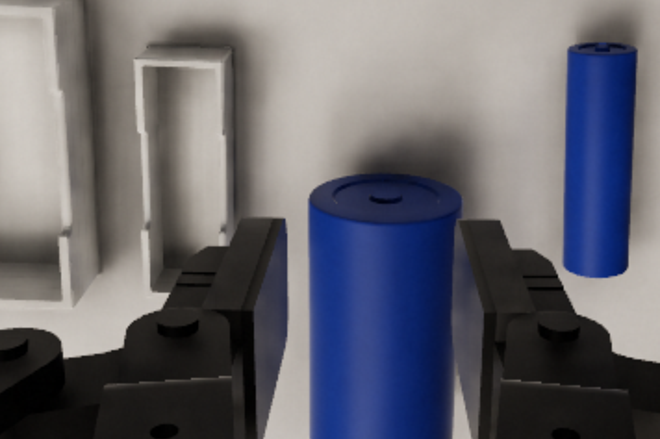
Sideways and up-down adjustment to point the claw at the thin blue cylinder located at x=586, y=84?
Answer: right 44 mm / up 20 mm
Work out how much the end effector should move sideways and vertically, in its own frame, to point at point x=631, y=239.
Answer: right 60 mm / down 19 mm
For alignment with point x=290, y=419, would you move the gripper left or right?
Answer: left
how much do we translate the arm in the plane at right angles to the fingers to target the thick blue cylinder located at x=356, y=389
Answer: left 3 mm / down 41 mm
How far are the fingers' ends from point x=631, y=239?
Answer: 95 mm
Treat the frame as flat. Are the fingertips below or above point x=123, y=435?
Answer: above
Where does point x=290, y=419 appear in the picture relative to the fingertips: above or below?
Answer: below
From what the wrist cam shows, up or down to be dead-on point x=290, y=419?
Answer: down
